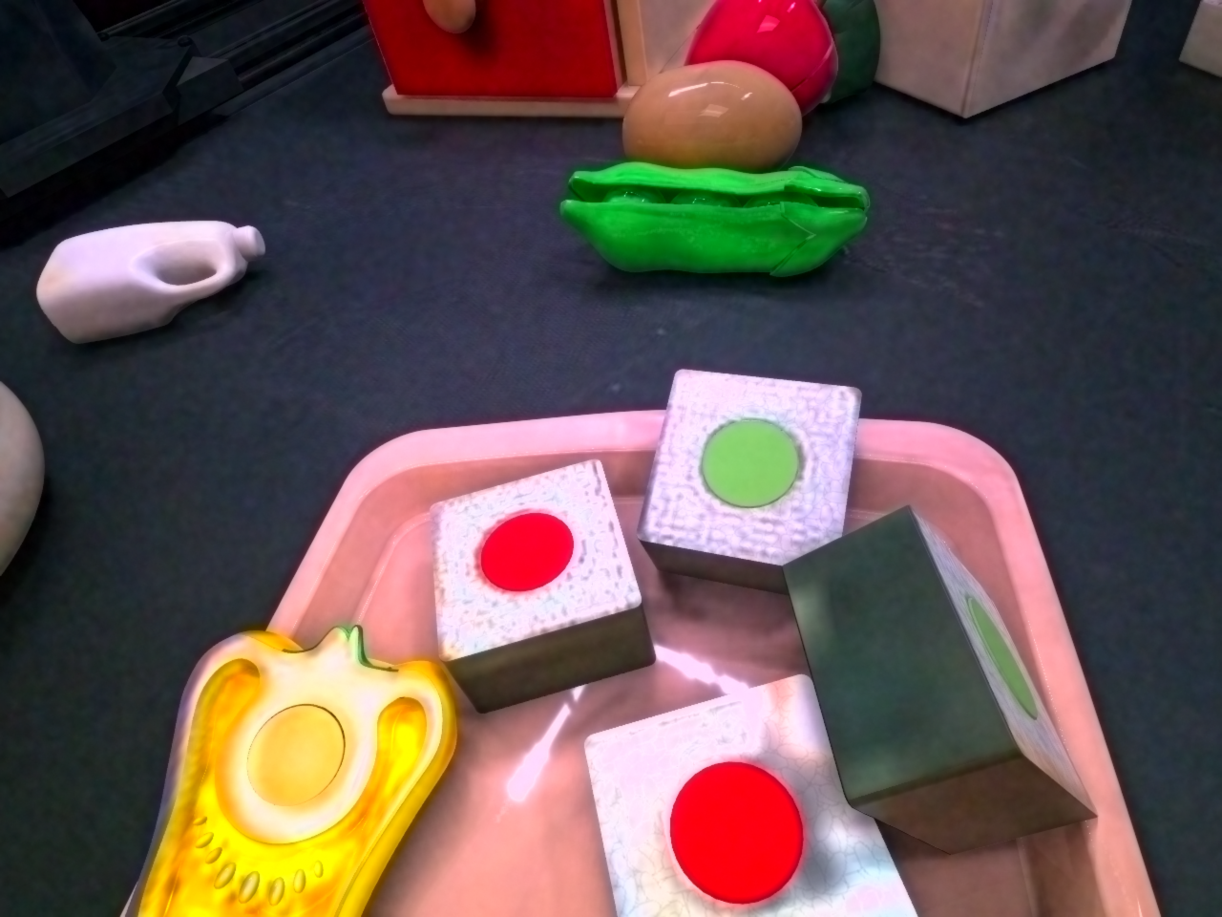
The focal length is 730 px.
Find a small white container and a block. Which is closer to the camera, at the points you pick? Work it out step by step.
Small white container: pixel (131, 274), depth ≈ 24.7 cm
Block: pixel (509, 607), depth ≈ 13.2 cm
Depths: 13.2 < 24.7
Answer: block
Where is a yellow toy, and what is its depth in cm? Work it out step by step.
Location: (258, 830)
Opposite edges: (170, 752), (415, 815)
Apparent size = √((415 - 170)² + (815 - 752)²) = 253 px
Physical size ≈ 4.2 cm
Depth = focal length · physical size / apparent size = 730 · 4.2 / 253 = 12.1 cm
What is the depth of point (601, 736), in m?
0.113
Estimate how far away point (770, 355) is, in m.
0.203
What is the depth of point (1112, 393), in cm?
17.4
